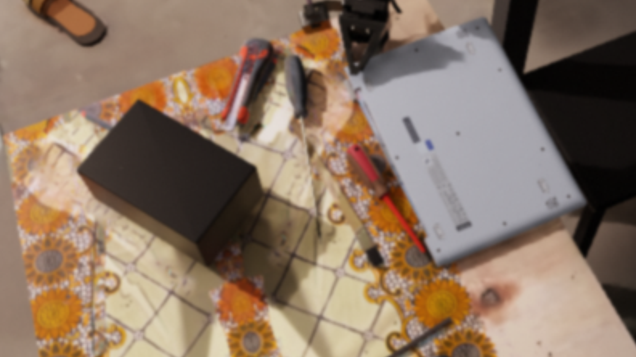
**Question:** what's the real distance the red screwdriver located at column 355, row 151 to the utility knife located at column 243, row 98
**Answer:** Around 0.19 m.

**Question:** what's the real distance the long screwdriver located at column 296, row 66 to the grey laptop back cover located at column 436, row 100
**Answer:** Around 0.21 m.

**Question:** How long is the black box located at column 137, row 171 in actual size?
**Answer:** Around 0.21 m.

